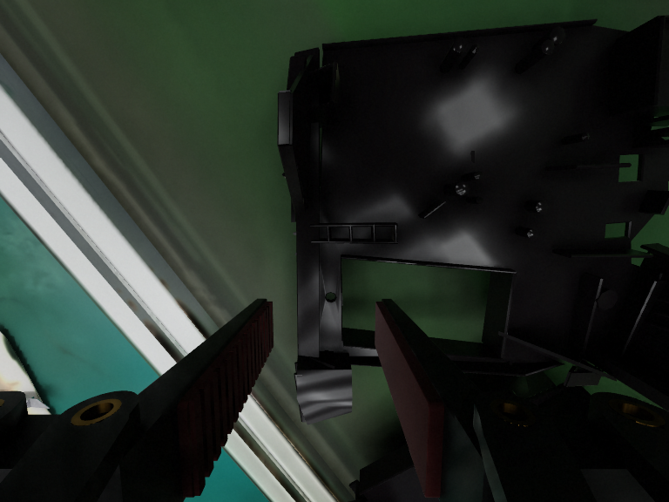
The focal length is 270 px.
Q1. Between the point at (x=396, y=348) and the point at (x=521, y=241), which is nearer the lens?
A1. The point at (x=396, y=348).

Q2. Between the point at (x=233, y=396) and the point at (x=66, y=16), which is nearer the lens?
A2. The point at (x=233, y=396).

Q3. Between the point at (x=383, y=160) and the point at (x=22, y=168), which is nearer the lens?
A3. The point at (x=383, y=160).

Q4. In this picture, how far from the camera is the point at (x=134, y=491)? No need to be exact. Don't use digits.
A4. Four centimetres.

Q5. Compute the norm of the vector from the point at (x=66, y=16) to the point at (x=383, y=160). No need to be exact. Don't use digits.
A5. Nineteen centimetres.

